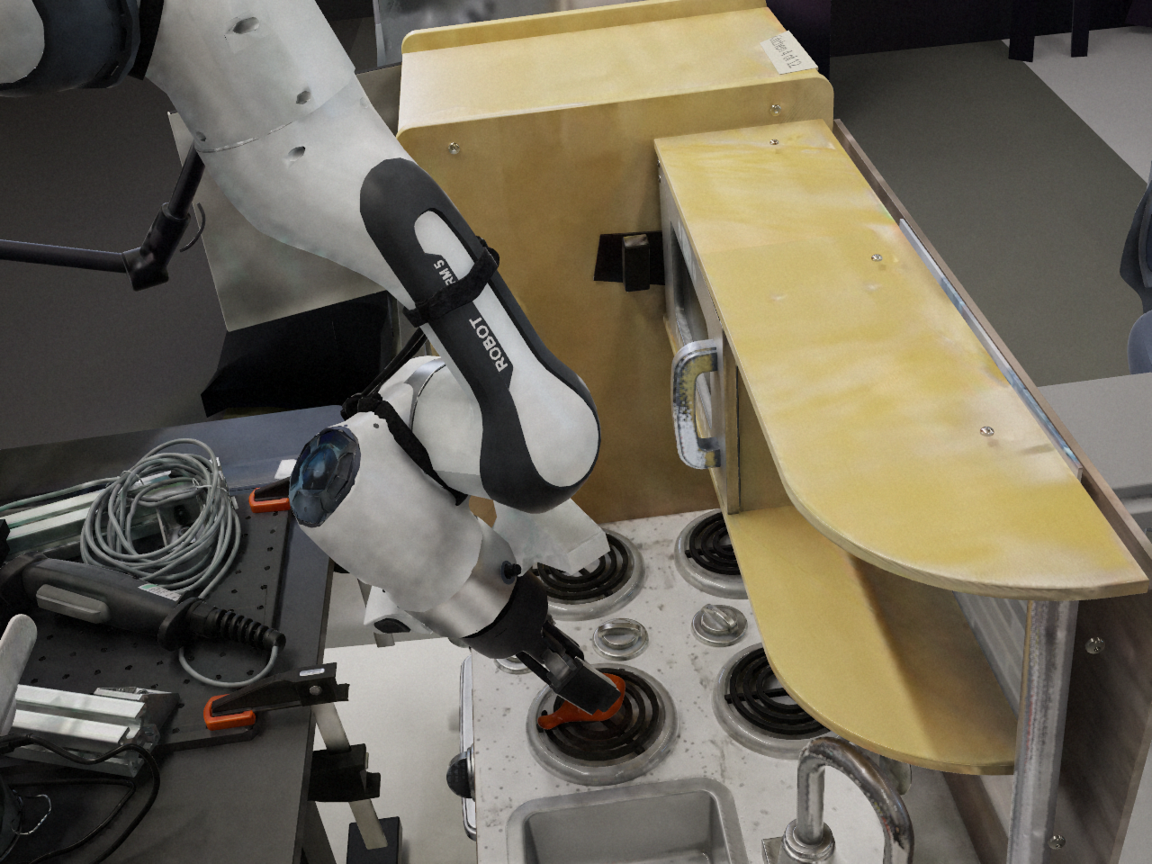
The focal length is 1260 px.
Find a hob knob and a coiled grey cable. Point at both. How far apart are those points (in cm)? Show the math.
Hob knob: pixel (628, 633), depth ≈ 118.4 cm
Coiled grey cable: pixel (212, 535), depth ≈ 109.7 cm
Difference across the image ≈ 37.9 cm
Depth difference = 118.4 - 109.7 = 8.7 cm
Distance = √(difference across the image² + depth difference²) = √(37.9² + 8.7²) = 38.9 cm
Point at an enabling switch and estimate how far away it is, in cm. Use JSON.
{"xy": [95, 603], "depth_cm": 102.6}
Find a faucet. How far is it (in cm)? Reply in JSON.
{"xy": [869, 787], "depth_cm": 80.0}
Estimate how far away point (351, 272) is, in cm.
140.1
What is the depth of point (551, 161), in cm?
111.1
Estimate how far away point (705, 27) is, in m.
1.29
